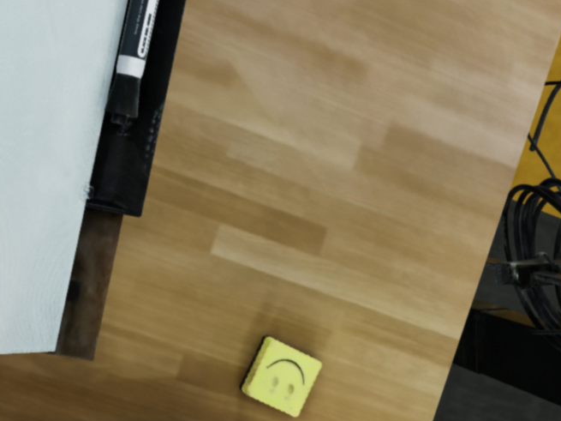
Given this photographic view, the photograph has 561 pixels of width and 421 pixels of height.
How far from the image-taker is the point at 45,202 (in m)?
0.60

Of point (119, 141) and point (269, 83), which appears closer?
point (119, 141)

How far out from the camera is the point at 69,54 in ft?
1.94

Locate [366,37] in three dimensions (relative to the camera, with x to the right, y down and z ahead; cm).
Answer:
(7.4, -14.9, 90.2)

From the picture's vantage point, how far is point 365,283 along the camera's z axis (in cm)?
91.2

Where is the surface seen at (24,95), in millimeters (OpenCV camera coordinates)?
(-138, -62, 562)

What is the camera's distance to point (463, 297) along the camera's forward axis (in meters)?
0.94

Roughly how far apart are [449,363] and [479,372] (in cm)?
39.4

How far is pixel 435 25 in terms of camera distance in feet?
3.02

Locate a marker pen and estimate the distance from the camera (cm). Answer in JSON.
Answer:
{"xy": [133, 42], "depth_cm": 62.7}

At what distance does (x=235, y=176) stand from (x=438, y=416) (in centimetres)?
100.6

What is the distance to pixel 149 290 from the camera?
0.86 m

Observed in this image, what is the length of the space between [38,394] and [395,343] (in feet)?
1.01

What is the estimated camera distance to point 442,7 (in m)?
0.92

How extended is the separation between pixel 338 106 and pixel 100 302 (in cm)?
33.0

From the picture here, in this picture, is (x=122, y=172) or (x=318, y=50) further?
(x=318, y=50)

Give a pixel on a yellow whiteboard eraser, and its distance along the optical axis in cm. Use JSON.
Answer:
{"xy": [288, 365], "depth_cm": 87.2}

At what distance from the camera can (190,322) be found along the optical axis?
2.847 ft

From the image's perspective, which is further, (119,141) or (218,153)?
(218,153)
